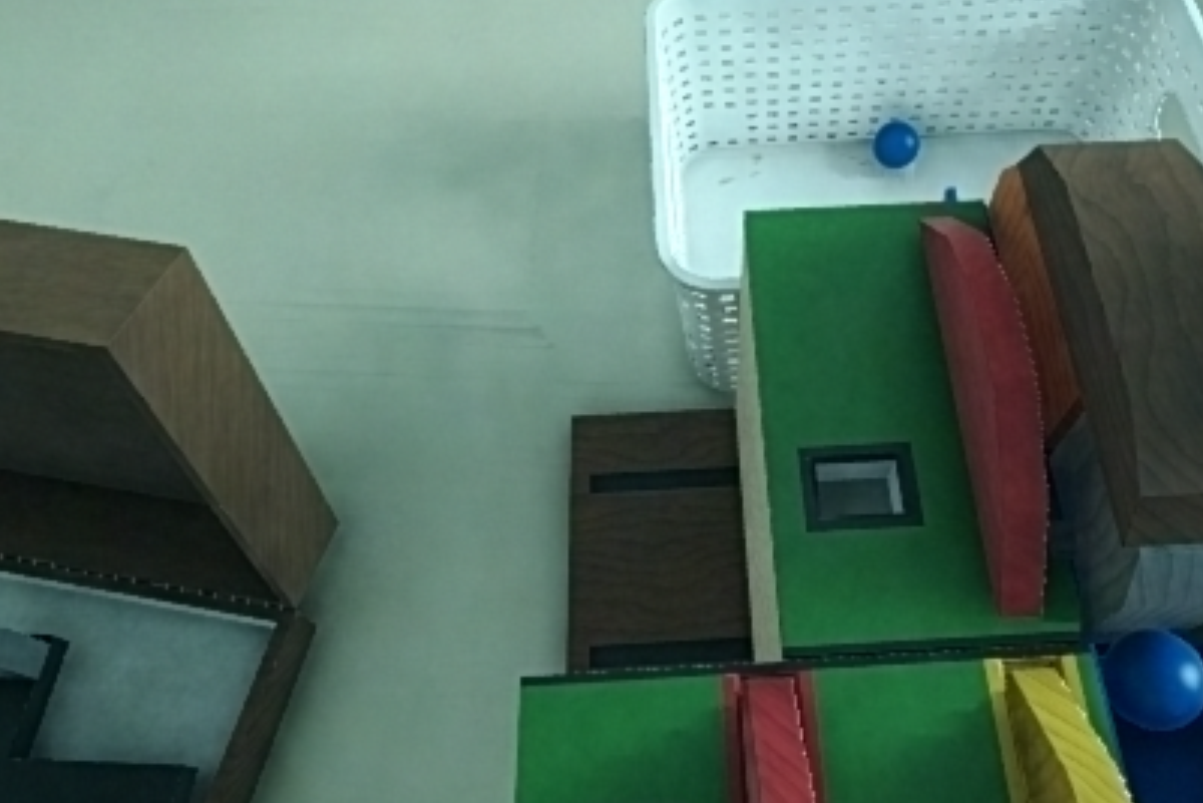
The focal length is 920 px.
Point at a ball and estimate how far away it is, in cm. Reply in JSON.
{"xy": [1138, 675], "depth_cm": 19.9}
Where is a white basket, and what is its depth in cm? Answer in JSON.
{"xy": [696, 257], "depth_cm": 41.0}
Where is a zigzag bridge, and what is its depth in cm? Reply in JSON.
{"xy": [13, 684], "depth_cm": 31.0}
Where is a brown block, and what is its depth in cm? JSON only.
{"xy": [1159, 224], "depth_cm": 19.8}
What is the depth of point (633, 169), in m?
0.44
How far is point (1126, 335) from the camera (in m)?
0.18
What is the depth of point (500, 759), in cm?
31.5
